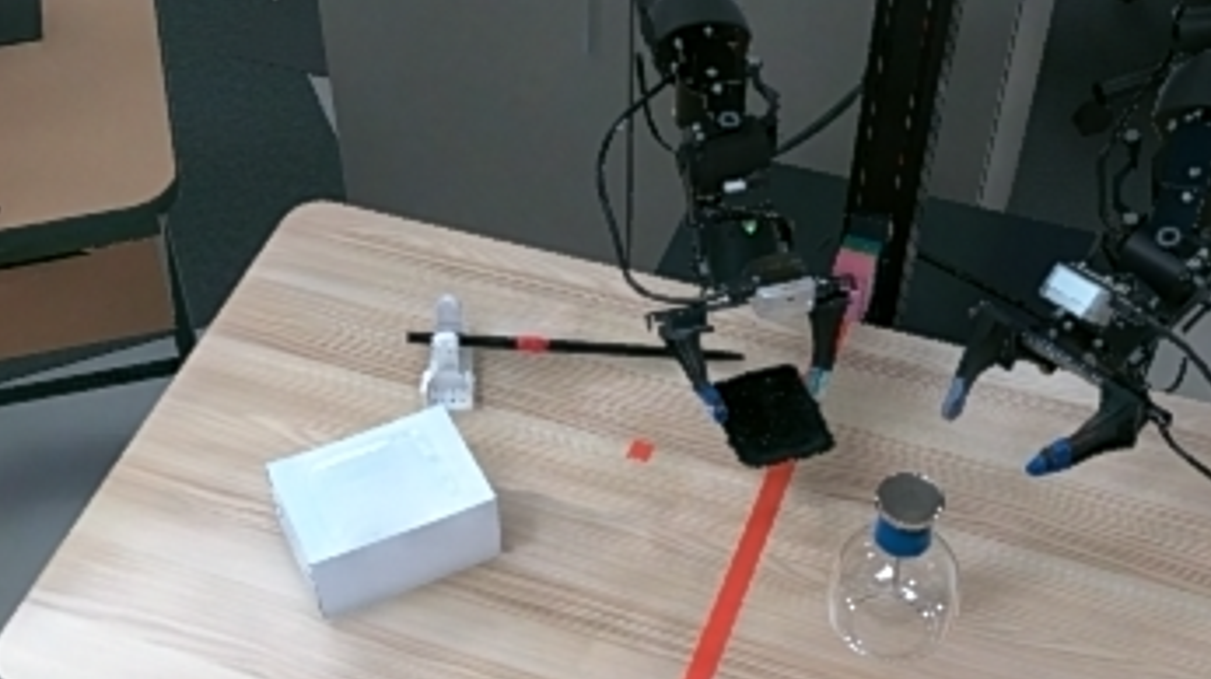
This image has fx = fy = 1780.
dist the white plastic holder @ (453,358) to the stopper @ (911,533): 45 centimetres.
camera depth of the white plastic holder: 154 centimetres.
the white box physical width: 16 centimetres.
